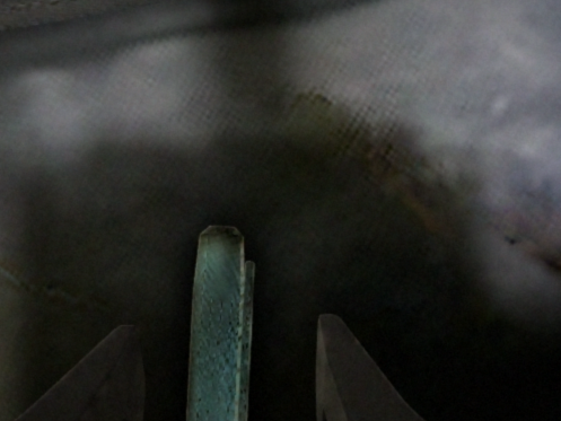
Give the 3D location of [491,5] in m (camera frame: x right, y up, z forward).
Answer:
(0.050, 0.048, 0.182)

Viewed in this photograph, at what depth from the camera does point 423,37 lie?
180mm

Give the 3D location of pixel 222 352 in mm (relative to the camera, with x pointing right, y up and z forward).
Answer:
(-12, -30, 157)

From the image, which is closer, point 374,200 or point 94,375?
point 94,375

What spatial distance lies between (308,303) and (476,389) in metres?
0.04

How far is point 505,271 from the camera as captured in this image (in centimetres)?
17.3

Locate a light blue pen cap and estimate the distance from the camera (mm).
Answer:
[230,358], 158 mm

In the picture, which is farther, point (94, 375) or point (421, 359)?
point (421, 359)

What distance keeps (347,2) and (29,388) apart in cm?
11.6

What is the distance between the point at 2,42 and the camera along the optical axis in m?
0.18

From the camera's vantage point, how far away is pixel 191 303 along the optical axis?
0.17m

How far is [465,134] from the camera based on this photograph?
177 millimetres

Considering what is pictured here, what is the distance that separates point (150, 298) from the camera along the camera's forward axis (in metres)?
0.17

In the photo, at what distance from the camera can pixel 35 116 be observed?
6.91 inches

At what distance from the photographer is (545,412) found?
16.8 cm

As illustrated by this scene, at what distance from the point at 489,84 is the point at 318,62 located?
40mm

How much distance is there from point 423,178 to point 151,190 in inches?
2.49
